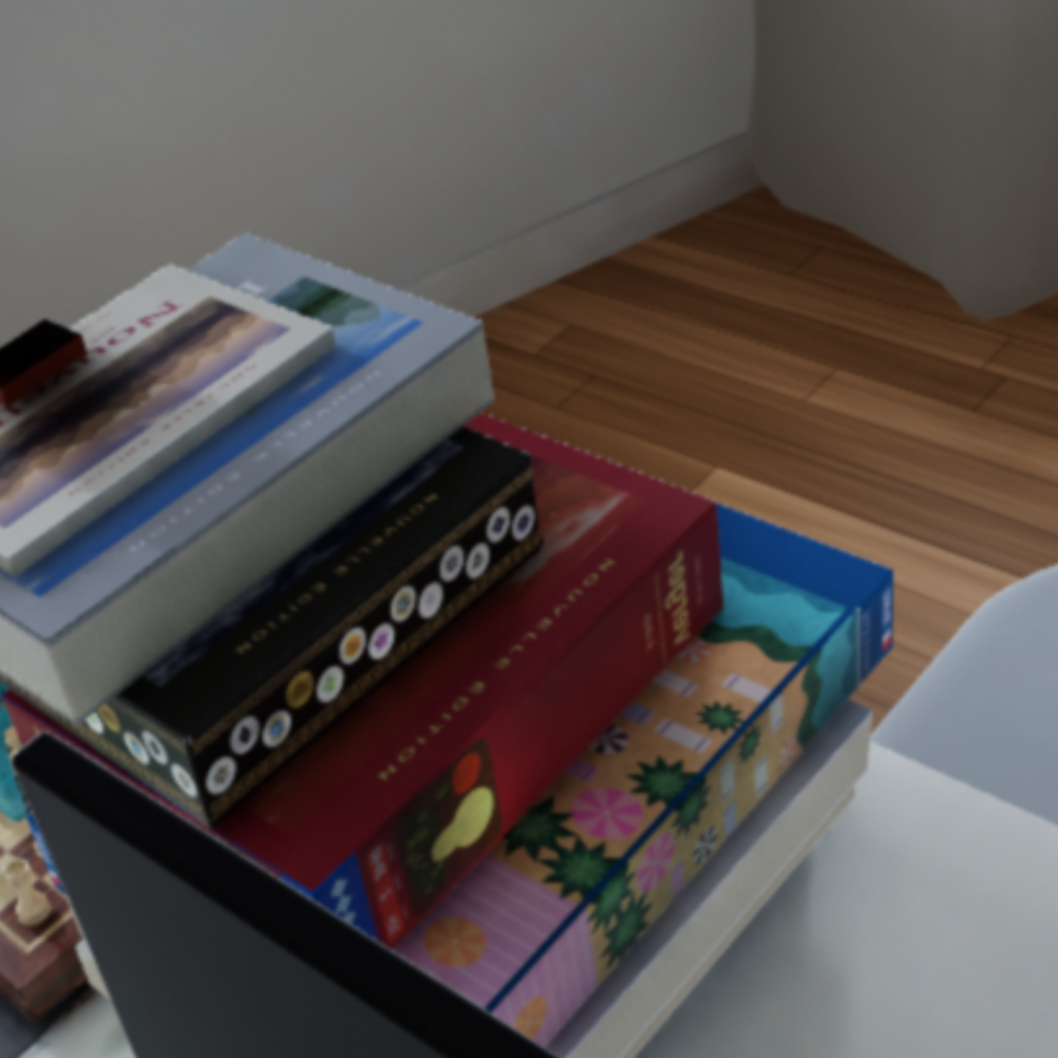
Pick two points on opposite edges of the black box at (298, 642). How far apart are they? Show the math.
Physical span ≈ 21.0 cm
Edges: (69, 728), (535, 554)
Span in pixels = √((535 - 69)² + (728 - 554)²) = 497 px
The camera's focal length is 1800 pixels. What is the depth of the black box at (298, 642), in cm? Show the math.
Depth = focal length × physical span / span in pixels = 1800 × 21.0 / 497 = 76.1 cm
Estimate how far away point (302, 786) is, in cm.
70.3
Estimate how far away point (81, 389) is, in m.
0.759
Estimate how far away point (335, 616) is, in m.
0.701
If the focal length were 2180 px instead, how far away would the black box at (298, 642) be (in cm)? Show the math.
Depth = focal length × physical span / span in pixels = 2180 × 21.0 / 497 = 92.1 cm
